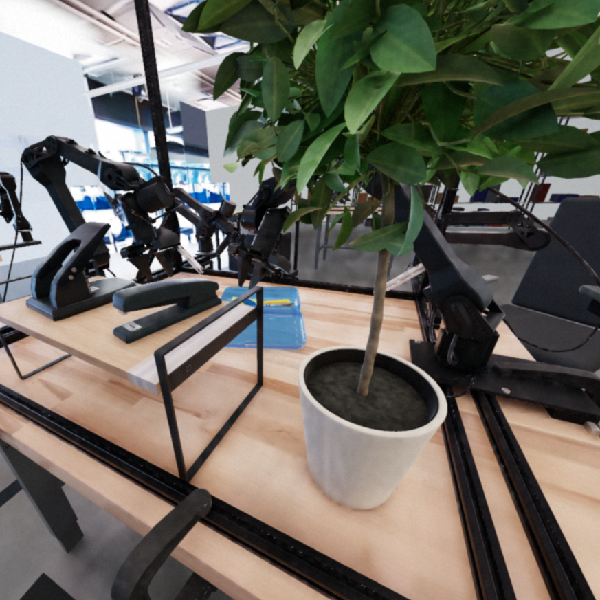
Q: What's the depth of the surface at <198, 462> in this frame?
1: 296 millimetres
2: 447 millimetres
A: 1
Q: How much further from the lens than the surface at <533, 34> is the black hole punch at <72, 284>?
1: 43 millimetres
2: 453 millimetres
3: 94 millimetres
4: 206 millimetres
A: 4
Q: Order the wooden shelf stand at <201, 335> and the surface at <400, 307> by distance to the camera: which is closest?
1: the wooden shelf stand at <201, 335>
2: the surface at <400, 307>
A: 1
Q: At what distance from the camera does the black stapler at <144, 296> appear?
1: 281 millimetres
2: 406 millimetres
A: 1
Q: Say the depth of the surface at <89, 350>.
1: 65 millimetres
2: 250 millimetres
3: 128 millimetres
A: 2
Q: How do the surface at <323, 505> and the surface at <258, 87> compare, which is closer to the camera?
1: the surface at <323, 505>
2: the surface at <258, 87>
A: 2
